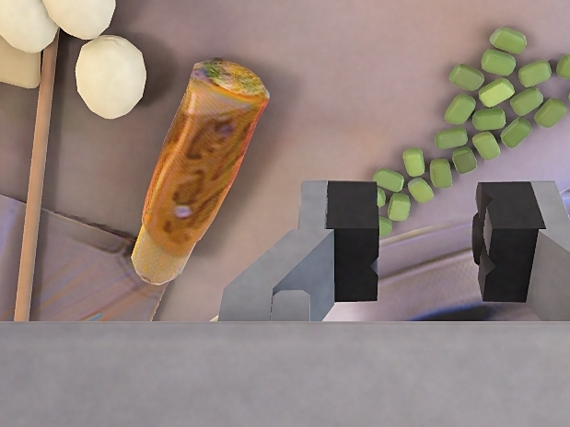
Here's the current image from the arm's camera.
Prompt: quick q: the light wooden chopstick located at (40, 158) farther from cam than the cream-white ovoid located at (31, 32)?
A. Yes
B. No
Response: A

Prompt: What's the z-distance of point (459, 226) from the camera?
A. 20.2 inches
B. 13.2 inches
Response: B

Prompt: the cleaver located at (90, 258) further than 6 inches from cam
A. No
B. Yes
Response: B

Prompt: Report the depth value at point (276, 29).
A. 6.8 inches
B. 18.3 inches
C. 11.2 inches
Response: C

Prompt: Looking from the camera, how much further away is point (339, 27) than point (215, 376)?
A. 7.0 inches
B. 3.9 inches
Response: A

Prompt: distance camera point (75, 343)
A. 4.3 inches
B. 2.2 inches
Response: A

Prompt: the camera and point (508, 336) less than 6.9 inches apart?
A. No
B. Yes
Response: B

